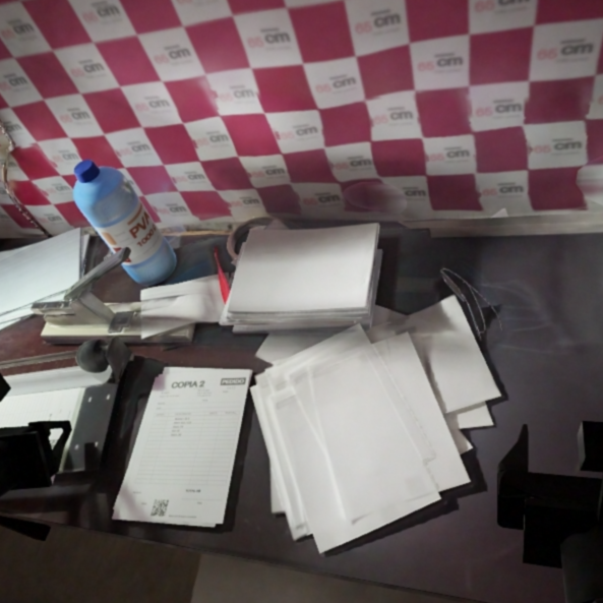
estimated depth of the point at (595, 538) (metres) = 0.343
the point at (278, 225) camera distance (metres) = 0.875
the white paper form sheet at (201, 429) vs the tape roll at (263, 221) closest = white paper form sheet
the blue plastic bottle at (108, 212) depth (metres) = 0.765
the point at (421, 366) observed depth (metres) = 0.671
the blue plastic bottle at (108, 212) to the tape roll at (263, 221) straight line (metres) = 0.249
